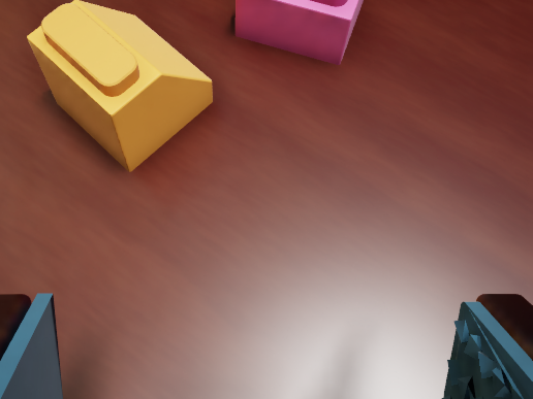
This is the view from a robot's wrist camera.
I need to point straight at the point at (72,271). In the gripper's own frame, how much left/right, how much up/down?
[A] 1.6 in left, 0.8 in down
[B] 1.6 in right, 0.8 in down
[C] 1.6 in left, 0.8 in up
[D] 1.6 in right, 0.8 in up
[A] 1.6 in left, 0.8 in down
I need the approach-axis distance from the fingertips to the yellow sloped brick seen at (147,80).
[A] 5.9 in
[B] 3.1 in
[B] 3.1 in
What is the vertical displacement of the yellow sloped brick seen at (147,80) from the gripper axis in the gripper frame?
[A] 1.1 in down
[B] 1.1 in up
[B] 1.1 in up
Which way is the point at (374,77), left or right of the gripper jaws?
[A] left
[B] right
[B] right
